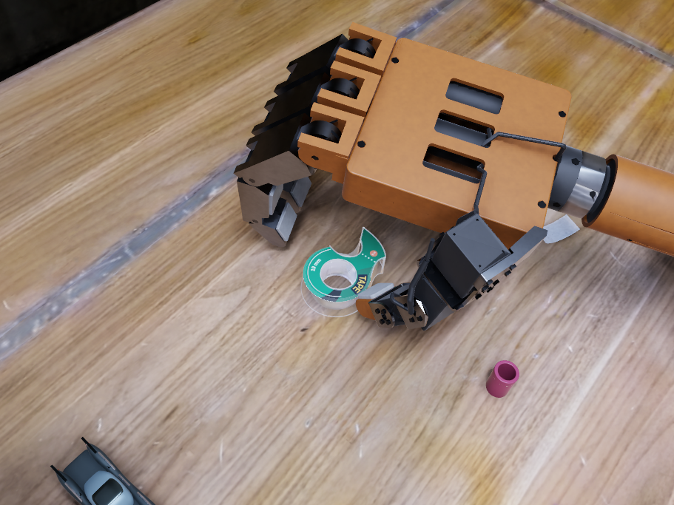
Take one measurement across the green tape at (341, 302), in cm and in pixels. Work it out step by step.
Physical size ≈ 8.4 cm
Opposite edges: (315, 311), (369, 230)
Apparent size = sqrt((369 - 315)^2 + (311 - 230)^2) = 97 px
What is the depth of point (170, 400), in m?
0.457
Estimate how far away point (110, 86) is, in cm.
65.9
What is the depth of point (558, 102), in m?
0.415
